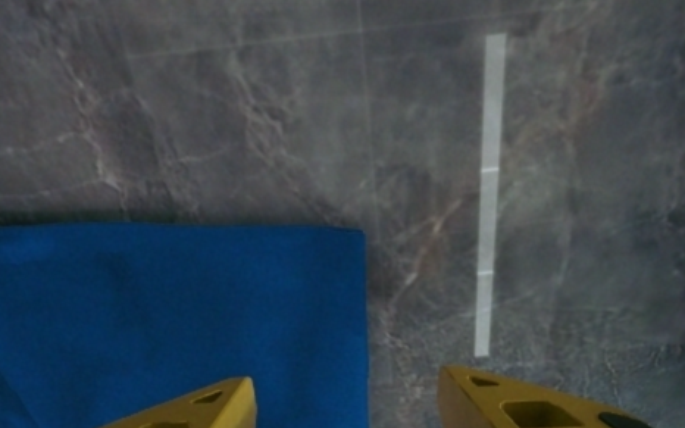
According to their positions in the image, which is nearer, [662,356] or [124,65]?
[124,65]

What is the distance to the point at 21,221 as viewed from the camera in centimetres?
9.5

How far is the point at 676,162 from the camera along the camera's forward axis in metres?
0.095

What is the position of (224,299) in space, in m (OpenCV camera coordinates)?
(-0.032, 0.024, 0.097)

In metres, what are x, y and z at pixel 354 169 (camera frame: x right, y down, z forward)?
(0.004, -0.011, 0.093)

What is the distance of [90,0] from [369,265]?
0.089 m

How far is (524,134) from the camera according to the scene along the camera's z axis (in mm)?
92

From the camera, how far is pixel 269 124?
89 mm

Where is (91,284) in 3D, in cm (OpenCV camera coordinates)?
(-6.6, 1.9, 9.4)

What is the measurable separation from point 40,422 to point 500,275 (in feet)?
0.495

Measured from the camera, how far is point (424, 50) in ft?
0.278

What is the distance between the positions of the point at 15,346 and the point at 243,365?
63 millimetres

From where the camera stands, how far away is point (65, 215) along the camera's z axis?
9.5cm

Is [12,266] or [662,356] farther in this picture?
[662,356]

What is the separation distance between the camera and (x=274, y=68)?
8.5 centimetres

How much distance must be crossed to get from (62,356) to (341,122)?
10.3 centimetres

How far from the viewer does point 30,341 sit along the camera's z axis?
3.90 inches

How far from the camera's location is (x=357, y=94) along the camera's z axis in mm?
87

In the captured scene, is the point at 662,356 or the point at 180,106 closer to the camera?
the point at 180,106

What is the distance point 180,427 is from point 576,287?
11.4 centimetres
